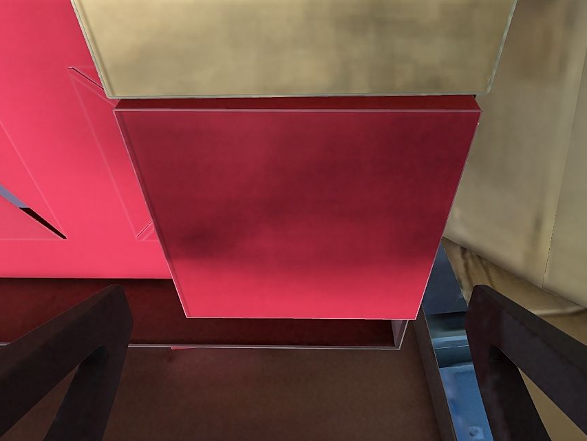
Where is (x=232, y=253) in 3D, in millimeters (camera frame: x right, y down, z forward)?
(-18, 9, 121)

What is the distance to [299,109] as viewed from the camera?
89mm

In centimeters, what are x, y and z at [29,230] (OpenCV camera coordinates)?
(-12.0, 0.4, 19.3)

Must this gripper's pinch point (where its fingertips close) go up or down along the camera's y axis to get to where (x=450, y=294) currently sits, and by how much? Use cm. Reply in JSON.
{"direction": "down", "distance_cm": 9.0}

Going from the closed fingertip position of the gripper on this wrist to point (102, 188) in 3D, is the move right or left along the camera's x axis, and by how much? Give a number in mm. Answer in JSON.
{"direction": "left", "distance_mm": 79}

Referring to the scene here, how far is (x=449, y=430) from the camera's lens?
0.33 metres

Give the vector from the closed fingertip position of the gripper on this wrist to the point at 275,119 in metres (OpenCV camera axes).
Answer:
(-0.005, -0.044, -0.018)

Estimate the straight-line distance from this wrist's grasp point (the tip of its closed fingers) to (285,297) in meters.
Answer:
0.03

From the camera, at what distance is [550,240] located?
12.52 inches

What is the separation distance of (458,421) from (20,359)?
1.317ft

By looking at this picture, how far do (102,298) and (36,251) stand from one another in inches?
5.09

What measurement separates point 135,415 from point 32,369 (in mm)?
313

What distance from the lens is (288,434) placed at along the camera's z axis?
1.115ft

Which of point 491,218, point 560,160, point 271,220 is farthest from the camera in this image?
point 491,218

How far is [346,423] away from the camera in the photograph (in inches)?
13.60

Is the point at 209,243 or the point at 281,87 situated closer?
the point at 281,87

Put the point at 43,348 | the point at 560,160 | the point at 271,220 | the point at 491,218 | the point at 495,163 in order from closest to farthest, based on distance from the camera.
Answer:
the point at 43,348 < the point at 271,220 < the point at 560,160 < the point at 495,163 < the point at 491,218

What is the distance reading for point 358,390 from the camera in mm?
360

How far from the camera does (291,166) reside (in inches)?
3.90

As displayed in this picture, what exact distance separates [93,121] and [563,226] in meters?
0.31

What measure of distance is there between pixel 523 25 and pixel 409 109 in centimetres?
20.9

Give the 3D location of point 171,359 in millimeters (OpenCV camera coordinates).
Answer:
(-107, 122, 369)

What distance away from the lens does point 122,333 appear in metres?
0.11

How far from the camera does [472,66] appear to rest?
0.08 meters

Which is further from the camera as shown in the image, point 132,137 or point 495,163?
point 495,163

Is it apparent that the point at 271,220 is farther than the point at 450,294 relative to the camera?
No

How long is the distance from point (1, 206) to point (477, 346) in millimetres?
199
